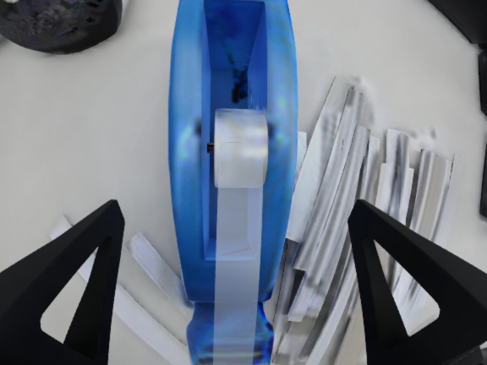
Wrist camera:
Query: Tell me the along-axis distance from the gripper's tips to the blue tape dispenser near (x=233, y=90). No need to be exact. Spell it out.
Result: twelve centimetres
Query: L/R offset to the whitish strip near (x=150, y=262) from the tips? No need to be exact. Spell it out.
Result: left: seven centimetres
Query: Looking at this frame, how far are the fingertips from point (x=369, y=104)? No need to be exact. Spell it out.
Result: eighteen centimetres
Query: fingertips—point (x=34, y=216) distance? No need to be exact. Spell it out.
Result: twenty-two centimetres
Query: What's the camera depth reading for the whitish strip near (x=150, y=262)? No need to be exact. Spell it out.
Result: twenty centimetres
Query: Point (x=445, y=112), left of the hand or right of it?
Result: right
